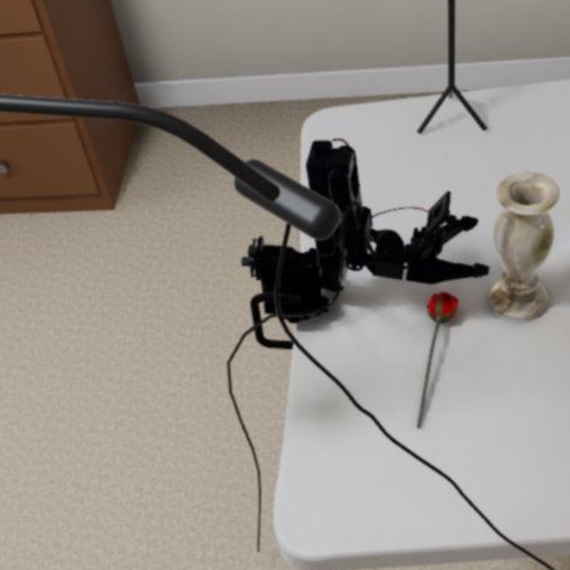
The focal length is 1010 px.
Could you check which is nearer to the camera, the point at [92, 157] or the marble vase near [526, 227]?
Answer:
the marble vase near [526, 227]
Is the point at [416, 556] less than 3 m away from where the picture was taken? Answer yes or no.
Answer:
yes
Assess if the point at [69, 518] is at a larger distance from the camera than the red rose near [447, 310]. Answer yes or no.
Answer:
yes
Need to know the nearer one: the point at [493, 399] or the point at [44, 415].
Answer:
the point at [493, 399]
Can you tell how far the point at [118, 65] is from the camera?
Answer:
2.84 m
